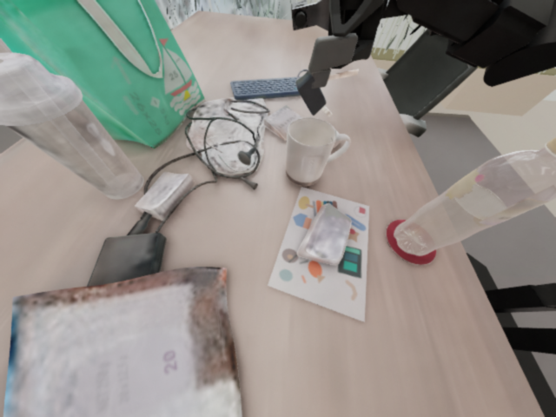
From the look of it, the white cup at (314, 135) is 0.367 meters from the camera.
The distance between the camera and the small white block at (182, 183) comes out to 0.344 meters.
The range from the camera to the blue computer keyboard at (242, 86) is 0.589 meters.
Comparing pixel (347, 44) with the white sticker sheet at (330, 285), the nearer to the camera is pixel (347, 44).
From the translucent bottle at (59, 133) to pixel (347, 44) it is 0.380 meters.
